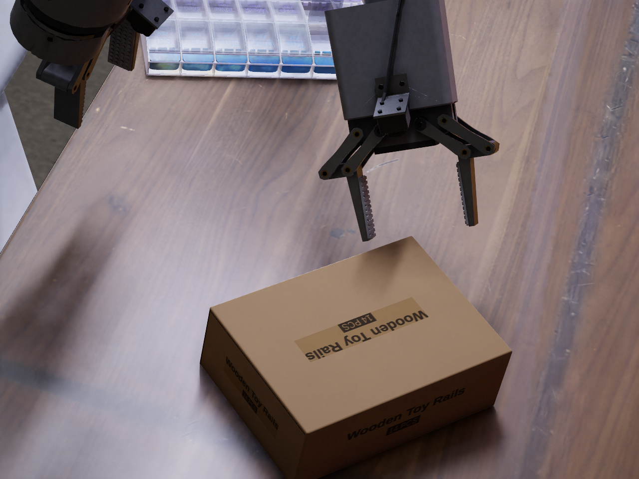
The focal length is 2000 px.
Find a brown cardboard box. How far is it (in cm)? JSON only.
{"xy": [365, 373], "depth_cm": 158.7}
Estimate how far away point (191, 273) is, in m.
1.730
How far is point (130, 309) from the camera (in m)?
1.689
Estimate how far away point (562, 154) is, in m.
1.926
